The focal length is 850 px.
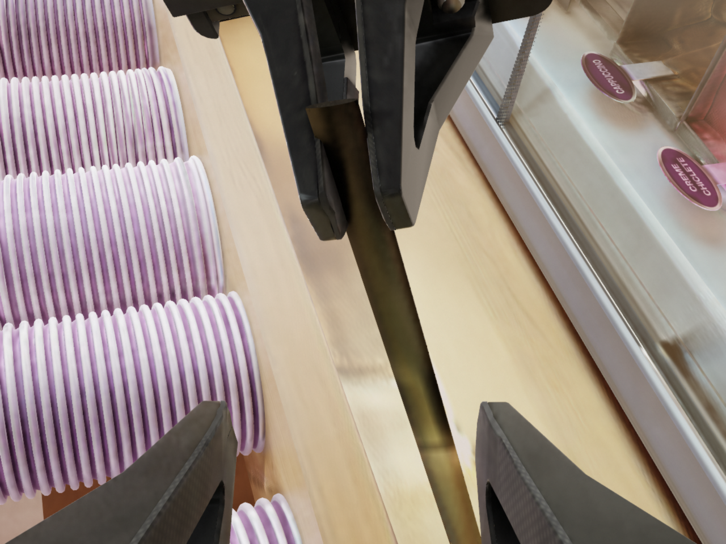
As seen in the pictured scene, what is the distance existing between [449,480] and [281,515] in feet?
0.77

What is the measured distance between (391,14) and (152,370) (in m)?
0.33

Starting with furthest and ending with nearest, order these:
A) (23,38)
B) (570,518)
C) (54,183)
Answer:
(23,38)
(54,183)
(570,518)

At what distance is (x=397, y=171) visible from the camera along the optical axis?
0.487 feet

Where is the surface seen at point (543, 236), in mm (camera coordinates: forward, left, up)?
(703, -150, 30)

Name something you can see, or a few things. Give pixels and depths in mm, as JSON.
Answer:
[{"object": "display freezer", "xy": [525, 198], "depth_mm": 720}]

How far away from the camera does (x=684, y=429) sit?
56.6 cm

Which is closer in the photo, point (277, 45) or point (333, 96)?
point (277, 45)

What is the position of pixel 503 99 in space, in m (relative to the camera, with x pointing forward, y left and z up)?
(0.753, -0.125, 0.154)

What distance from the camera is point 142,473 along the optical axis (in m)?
0.11

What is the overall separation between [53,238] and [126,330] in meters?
0.08

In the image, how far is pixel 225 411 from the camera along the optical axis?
14.0 cm

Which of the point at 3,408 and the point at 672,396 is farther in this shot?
the point at 672,396

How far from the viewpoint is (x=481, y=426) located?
142 mm

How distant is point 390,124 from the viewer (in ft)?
0.49

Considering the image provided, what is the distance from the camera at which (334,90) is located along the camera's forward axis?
0.620 feet

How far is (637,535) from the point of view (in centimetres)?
9.5

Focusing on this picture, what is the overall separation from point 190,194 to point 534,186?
31.1cm
